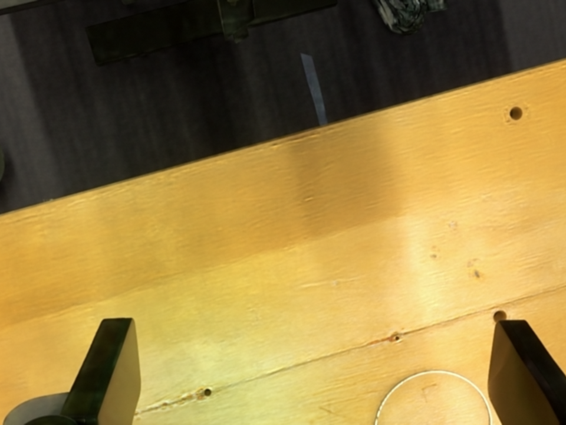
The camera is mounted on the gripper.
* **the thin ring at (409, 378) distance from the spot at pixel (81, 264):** 22.2 centimeters.
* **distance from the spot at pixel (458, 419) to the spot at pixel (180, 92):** 92.6 centimeters.
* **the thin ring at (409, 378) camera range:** 45.3 centimeters.
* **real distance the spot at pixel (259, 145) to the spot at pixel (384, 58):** 91.6 centimeters.
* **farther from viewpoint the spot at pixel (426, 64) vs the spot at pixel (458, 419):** The spot at pixel (426, 64).
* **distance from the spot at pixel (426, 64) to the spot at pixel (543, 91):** 88.5 centimeters.
